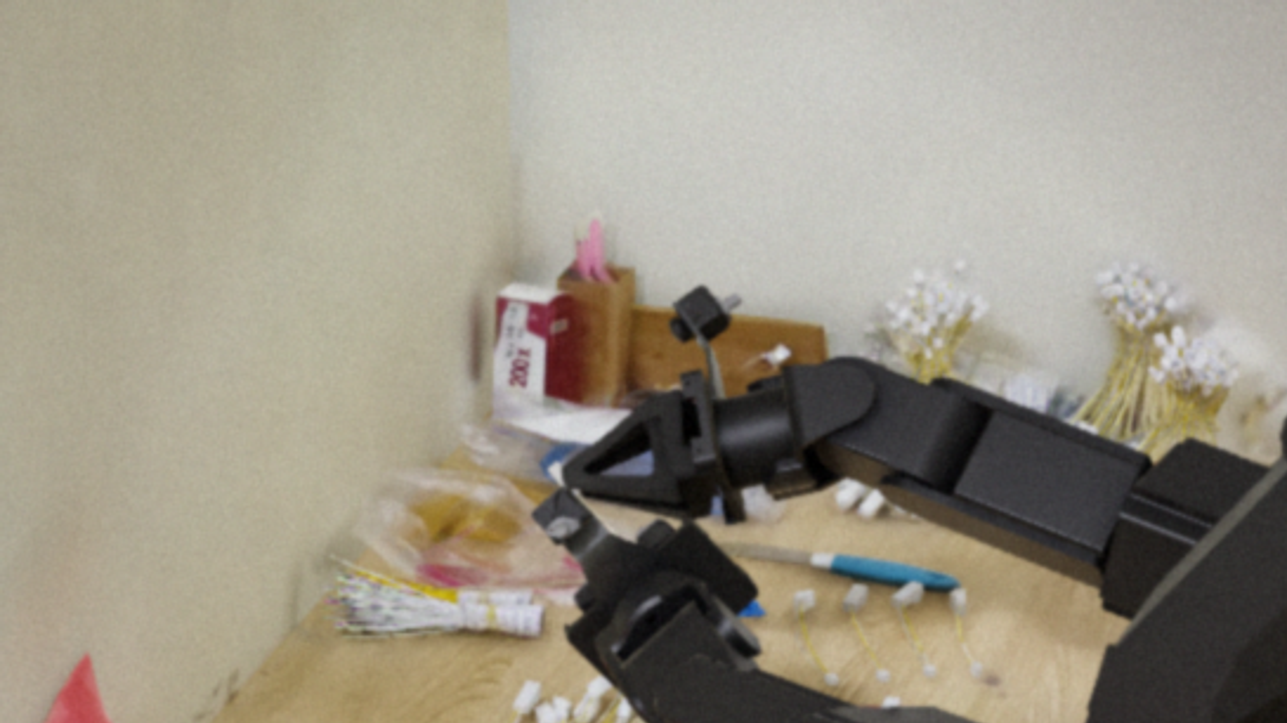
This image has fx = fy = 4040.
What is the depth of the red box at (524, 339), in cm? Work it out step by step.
True span ≈ 4.7 cm
Edge pixels: (494, 338), (554, 341)
Apparent span = sqrt((554 - 494)^2 + (341 - 338)^2) = 60 px
Depth = focal length * true span / apparent span = 4040 * 4.7 / 60 = 316.5 cm
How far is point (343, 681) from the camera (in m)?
2.65
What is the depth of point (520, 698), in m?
2.58
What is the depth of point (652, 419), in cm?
246.7
